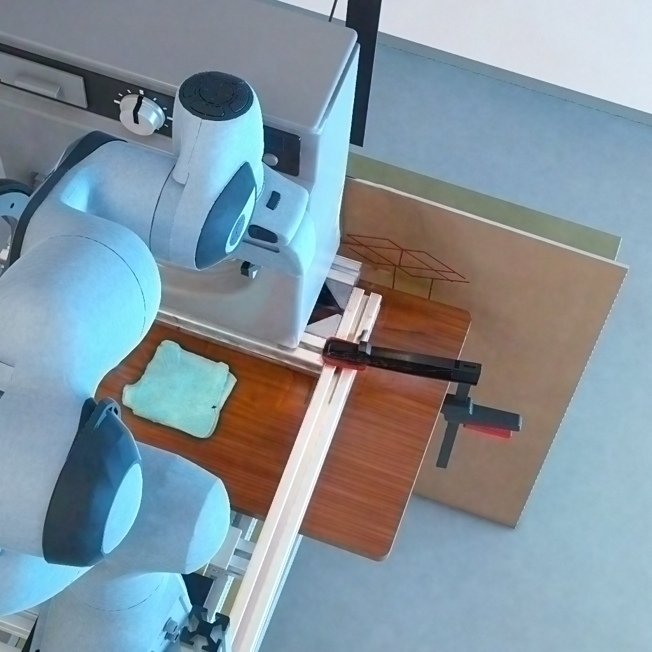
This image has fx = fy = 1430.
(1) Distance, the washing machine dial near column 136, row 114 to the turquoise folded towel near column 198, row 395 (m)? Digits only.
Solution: 0.46
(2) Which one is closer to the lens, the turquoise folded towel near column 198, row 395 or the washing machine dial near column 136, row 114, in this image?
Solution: washing machine dial
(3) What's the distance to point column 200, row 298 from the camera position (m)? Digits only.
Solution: 1.80
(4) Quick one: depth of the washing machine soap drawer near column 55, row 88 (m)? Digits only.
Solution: 1.52
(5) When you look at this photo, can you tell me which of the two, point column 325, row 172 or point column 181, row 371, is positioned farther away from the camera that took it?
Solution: point column 181, row 371
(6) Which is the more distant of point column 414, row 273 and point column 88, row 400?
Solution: point column 414, row 273
